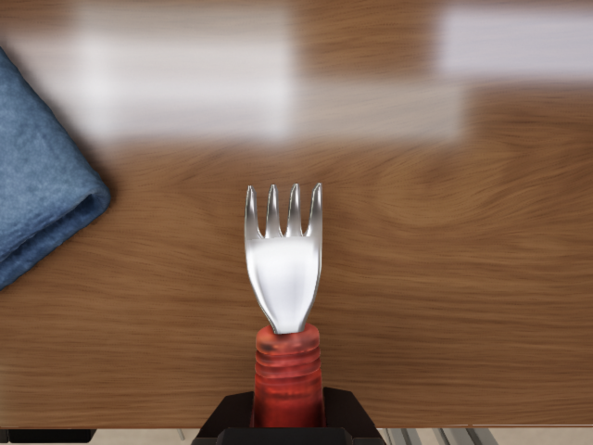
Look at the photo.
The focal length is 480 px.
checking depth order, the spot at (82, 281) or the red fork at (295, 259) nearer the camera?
The red fork at (295, 259)
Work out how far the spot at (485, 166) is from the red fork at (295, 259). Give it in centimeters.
9.6 cm
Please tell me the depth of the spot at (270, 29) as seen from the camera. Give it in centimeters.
18.4 cm
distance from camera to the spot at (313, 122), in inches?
7.6 in
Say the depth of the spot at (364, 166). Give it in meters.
0.198 m
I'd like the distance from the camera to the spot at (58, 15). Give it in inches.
7.1 in
